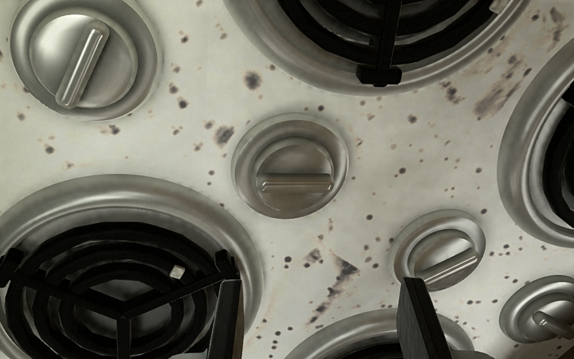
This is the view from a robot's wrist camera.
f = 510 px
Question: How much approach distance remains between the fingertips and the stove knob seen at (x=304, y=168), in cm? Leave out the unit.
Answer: 6.6

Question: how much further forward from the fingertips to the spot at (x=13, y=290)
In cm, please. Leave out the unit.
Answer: 4.4

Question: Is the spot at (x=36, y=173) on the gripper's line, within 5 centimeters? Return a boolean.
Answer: False

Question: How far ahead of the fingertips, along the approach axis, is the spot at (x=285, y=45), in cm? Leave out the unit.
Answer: 6.4

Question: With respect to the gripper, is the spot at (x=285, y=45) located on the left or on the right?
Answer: left

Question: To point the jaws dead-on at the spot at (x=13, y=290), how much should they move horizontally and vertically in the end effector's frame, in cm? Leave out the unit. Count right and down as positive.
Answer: -12.7, 3.5

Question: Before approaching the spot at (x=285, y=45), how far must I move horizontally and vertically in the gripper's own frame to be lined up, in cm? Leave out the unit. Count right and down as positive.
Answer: -1.1, -6.4

